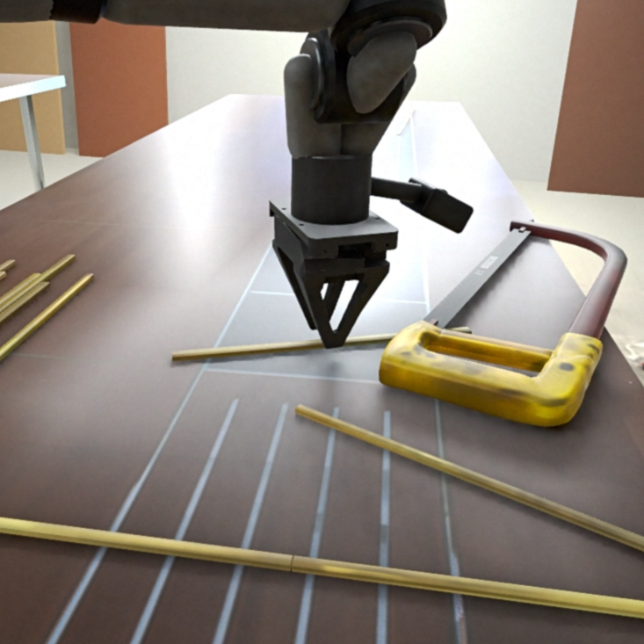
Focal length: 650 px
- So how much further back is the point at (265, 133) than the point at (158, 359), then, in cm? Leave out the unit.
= 89.1
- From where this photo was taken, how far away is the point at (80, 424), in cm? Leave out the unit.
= 41.4
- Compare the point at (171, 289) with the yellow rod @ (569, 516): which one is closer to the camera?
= yellow rod @ (569, 516)
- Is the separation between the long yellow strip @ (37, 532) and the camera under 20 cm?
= no
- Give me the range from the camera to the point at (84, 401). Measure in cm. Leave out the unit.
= 43.9
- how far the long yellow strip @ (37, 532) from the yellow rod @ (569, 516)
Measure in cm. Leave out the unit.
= 27.3
